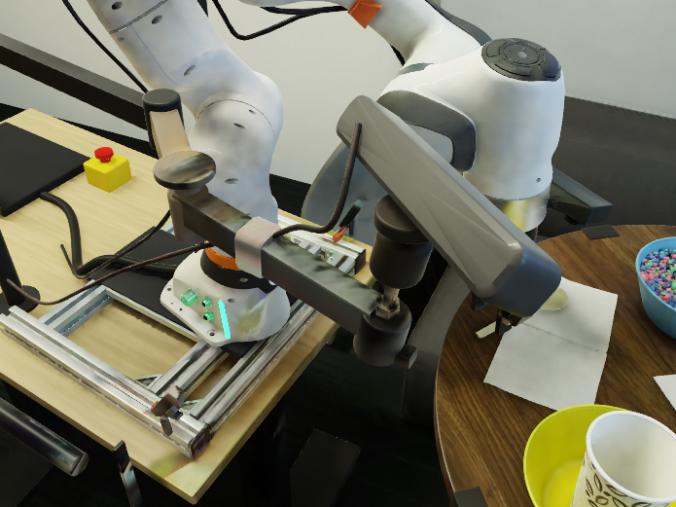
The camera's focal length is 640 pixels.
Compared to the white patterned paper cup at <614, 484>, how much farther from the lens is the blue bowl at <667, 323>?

Roughly 26.9 cm.

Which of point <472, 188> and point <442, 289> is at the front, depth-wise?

Point <472, 188>, by the look of it.

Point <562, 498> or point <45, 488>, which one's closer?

That's point <562, 498>.

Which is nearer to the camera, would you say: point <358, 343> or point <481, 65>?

Point <358, 343> is nearer the lens.

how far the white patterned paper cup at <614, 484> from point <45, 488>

Just about 168.5 cm.

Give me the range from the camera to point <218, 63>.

Maybe 78.7 cm.

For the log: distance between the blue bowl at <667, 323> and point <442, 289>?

Somewhere around 107.4 cm.

